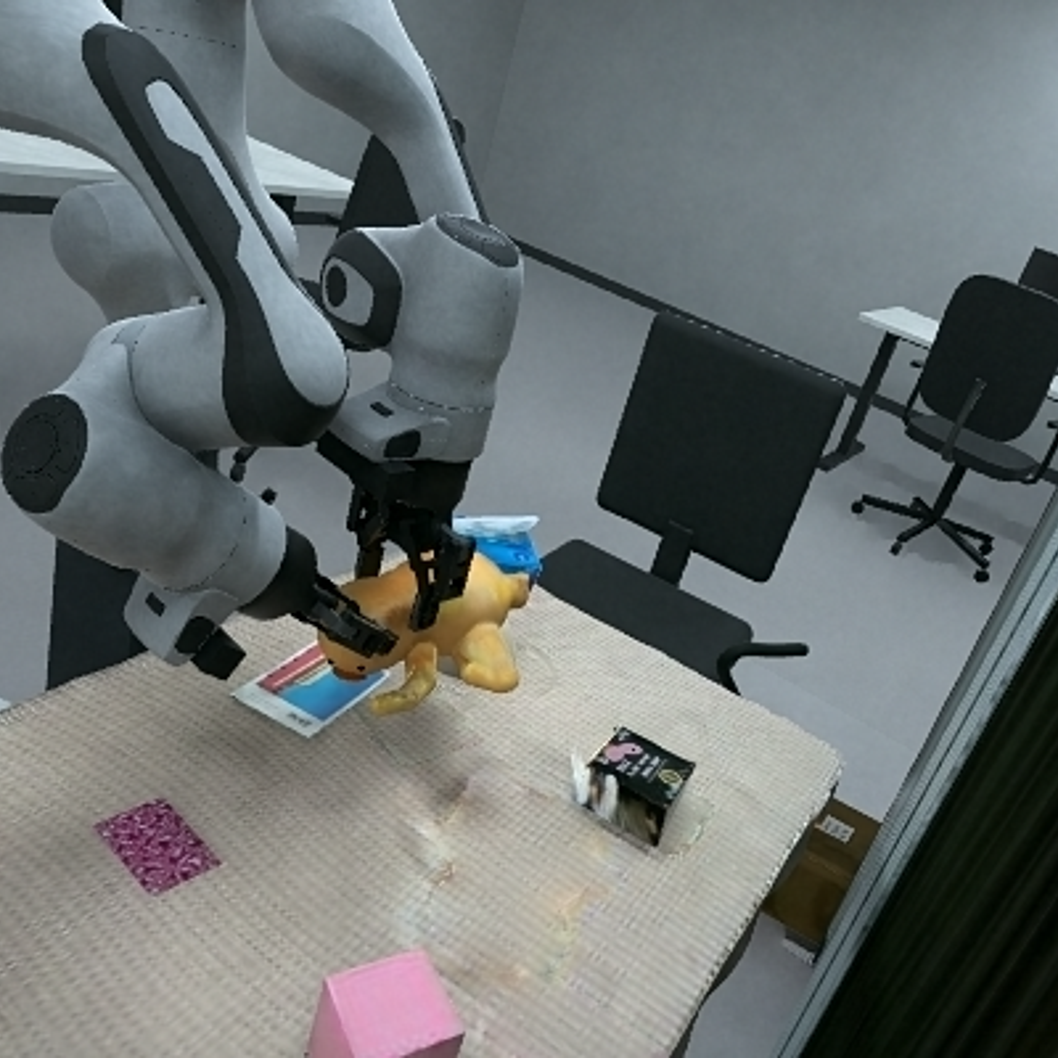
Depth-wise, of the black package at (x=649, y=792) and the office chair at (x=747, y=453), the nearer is the black package.
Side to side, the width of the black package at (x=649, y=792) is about 0.11 metres.
